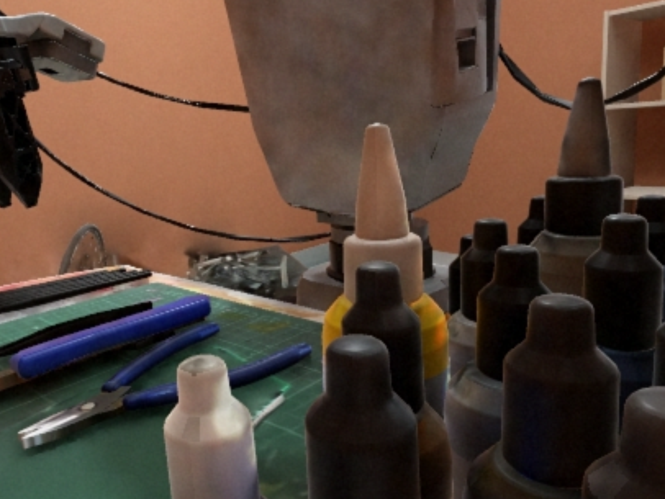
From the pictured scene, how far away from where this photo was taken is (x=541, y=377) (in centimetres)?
9.3

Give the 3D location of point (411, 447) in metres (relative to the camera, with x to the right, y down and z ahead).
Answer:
(0.011, 0.028, 0.079)

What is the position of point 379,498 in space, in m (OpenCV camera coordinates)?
(0.006, 0.035, 0.077)

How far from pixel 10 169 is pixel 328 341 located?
10.87 inches

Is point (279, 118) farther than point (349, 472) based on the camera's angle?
Yes

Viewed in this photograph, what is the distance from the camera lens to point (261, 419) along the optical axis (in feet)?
0.753

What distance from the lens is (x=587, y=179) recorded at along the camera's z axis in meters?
0.169

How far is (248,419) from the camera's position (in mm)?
104

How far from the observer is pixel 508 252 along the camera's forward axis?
0.423ft

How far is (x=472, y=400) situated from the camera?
0.433ft

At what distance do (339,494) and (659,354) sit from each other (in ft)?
0.239

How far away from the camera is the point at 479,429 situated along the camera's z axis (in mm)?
129

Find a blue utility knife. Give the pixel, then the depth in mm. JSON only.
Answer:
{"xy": [122, 337], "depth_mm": 292}

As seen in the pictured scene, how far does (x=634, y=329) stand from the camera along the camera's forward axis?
0.135 m

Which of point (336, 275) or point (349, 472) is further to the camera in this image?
point (336, 275)

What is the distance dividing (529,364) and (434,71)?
0.292 m

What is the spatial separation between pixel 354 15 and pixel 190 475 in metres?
0.313
